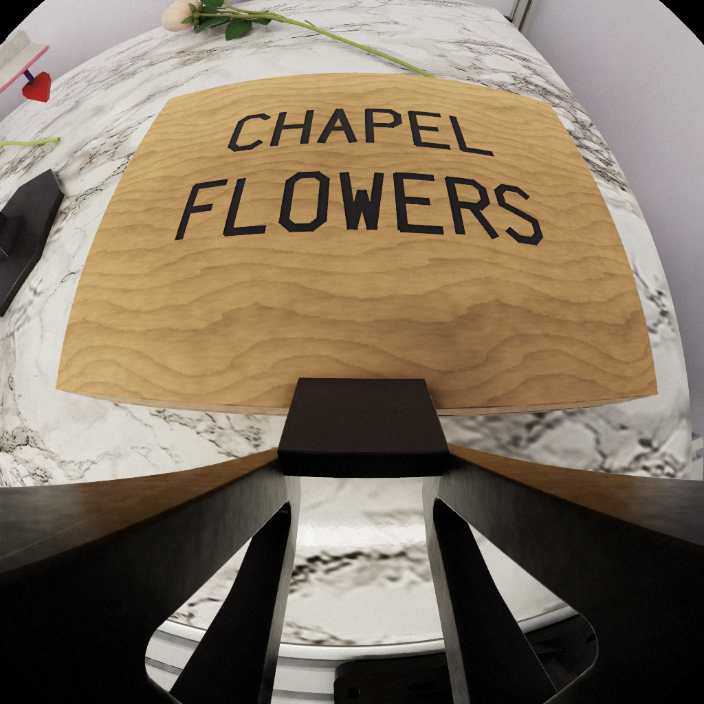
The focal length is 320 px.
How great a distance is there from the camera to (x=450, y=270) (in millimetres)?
82

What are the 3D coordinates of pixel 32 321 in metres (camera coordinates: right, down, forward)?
(-0.228, -0.022, 0.148)

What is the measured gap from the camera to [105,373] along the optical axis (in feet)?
0.246

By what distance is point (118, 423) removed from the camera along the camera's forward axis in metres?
0.135

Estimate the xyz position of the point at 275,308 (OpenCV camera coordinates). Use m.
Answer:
(-0.019, -0.011, 0.079)

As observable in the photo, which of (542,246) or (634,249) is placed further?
(634,249)

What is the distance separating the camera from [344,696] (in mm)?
96

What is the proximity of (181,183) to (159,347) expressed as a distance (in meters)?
0.062

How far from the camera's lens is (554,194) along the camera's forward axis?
0.300 feet

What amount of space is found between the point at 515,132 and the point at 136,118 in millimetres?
302

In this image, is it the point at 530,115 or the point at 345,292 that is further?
the point at 530,115

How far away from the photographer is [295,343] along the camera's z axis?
77mm

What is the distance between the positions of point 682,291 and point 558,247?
26.6 cm

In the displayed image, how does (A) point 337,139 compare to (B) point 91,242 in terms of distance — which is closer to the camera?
(A) point 337,139

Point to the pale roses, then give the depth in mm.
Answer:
(236, 28), 213 mm

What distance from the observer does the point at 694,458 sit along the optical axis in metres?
0.158

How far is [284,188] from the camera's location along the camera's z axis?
0.090 m

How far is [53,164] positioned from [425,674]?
49.7 centimetres

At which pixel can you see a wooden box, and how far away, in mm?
(474,208), 88 mm
